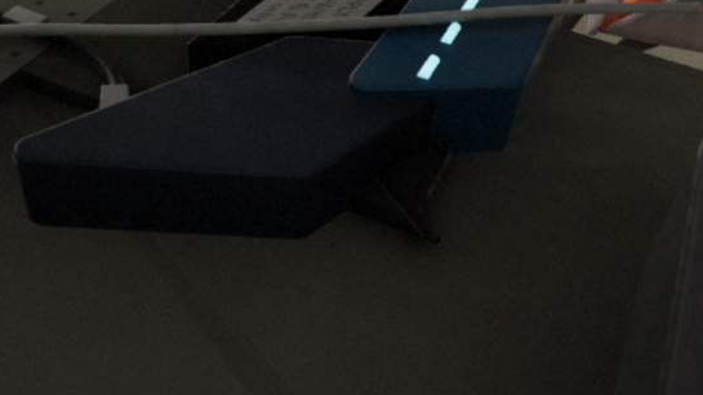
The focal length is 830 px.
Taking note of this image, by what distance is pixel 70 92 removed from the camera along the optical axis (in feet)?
1.531

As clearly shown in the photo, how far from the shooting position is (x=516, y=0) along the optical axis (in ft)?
1.640

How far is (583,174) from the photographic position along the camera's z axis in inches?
18.48

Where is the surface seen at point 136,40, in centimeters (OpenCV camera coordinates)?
(-13.2, -9.7, 50.2)

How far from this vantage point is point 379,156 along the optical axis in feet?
1.392

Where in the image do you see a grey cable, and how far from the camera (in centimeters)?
(357, 23), 45.9 centimeters

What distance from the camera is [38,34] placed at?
0.467 m

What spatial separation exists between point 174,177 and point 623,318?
22.2cm

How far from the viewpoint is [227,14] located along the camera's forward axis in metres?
0.492

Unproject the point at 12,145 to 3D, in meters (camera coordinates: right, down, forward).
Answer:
(-0.182, -0.029, 0.446)

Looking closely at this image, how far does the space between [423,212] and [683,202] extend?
13.5 cm

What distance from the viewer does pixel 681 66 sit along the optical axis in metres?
0.559

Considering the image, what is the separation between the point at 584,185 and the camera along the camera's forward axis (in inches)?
18.23

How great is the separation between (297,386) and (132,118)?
0.152 meters
